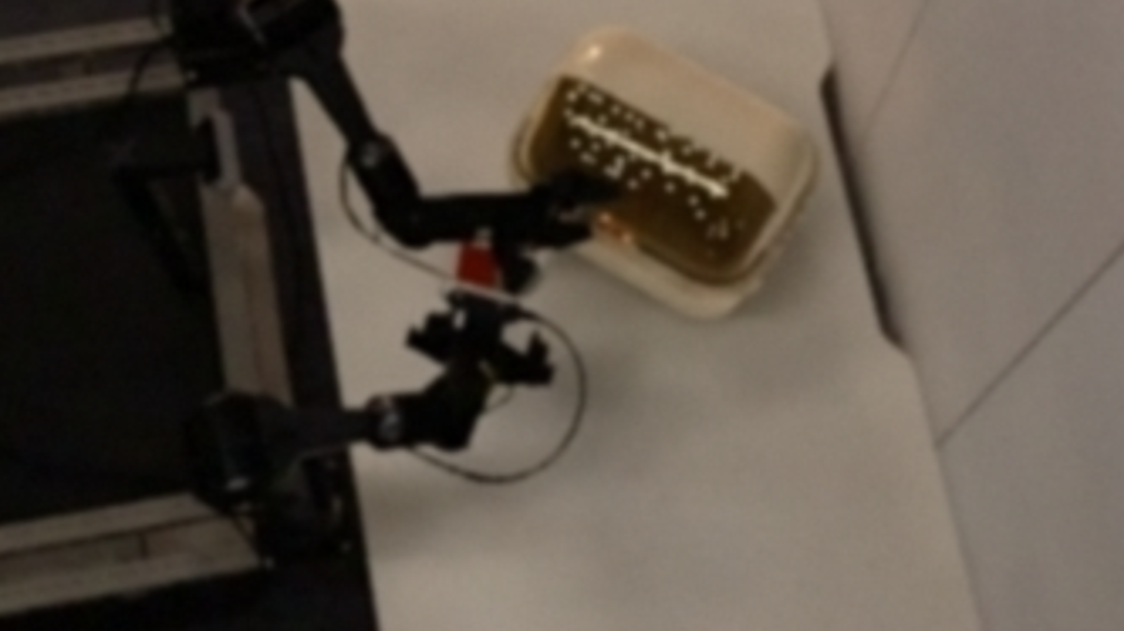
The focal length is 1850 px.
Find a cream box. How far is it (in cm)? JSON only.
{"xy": [639, 113], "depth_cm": 211.9}
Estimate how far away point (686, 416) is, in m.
2.273
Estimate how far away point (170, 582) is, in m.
2.118
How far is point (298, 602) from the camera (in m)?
2.915
